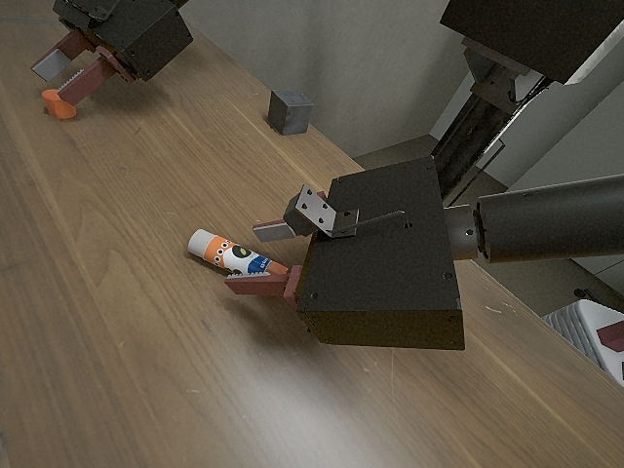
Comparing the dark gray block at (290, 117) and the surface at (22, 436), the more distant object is the dark gray block at (290, 117).
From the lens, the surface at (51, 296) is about 21.6cm away.
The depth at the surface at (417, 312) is 13.1cm.
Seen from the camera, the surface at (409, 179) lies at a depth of 20.5cm.
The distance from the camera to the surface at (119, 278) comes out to 23.8cm.
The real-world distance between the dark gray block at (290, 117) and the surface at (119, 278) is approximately 33.1cm.
